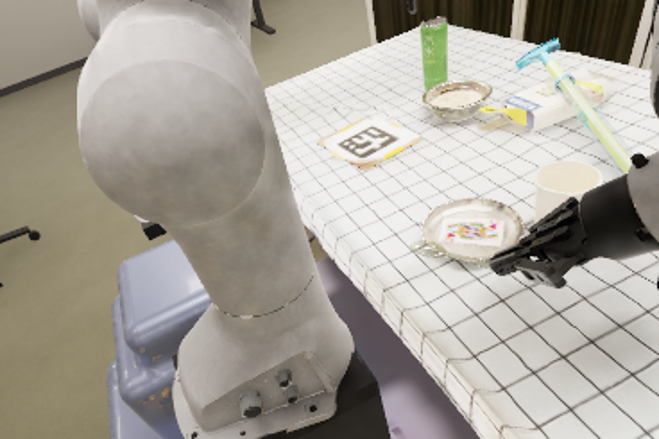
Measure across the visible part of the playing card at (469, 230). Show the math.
True size ≈ 8.2 cm
Edges: (442, 228), (502, 233)
Apparent size = √((502 - 442)² + (233 - 228)²) = 60 px
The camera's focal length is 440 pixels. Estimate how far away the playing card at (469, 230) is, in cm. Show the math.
Distance = focal length × true size / apparent size = 440 × 8.2 / 60 = 60.1 cm
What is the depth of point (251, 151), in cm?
22.8
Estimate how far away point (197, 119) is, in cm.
20.5
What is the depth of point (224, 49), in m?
0.229
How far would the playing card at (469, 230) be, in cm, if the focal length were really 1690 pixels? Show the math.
Distance = focal length × true size / apparent size = 1690 × 8.2 / 60 = 231.0 cm
